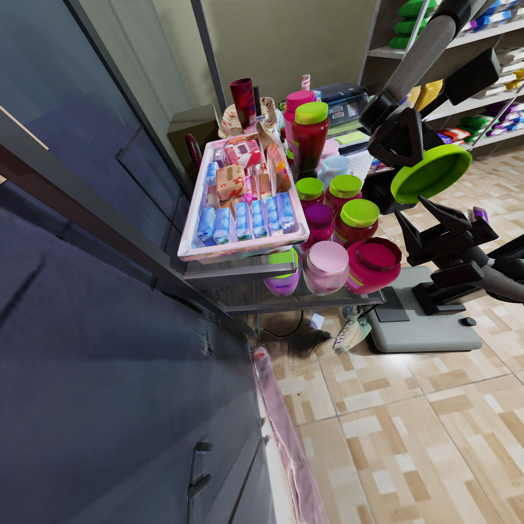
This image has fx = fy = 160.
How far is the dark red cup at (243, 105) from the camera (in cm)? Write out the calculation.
Real size ≈ 6.7 cm
Edges: (235, 108), (255, 103)
Apparent size = √((255 − 235)² + (108 − 103)²) = 21 px
Depth = focal length × real size ÷ apparent size = 160 × 6.7 ÷ 21 = 51.0 cm
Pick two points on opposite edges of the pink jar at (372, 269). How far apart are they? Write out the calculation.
Real size ≈ 13.4 cm
Edges: (371, 292), (375, 237)
Apparent size = √((375 − 371)² + (292 − 237)²) = 55 px
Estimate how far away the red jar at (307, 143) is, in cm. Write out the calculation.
Real size ≈ 9.7 cm
Edges: (292, 144), (325, 143)
Apparent size = √((325 − 292)² + (144 − 143)²) = 33 px
Depth = focal length × real size ÷ apparent size = 160 × 9.7 ÷ 33 = 47.0 cm
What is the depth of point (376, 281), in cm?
33.7
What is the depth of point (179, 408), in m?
0.298
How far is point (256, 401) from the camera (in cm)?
81.8
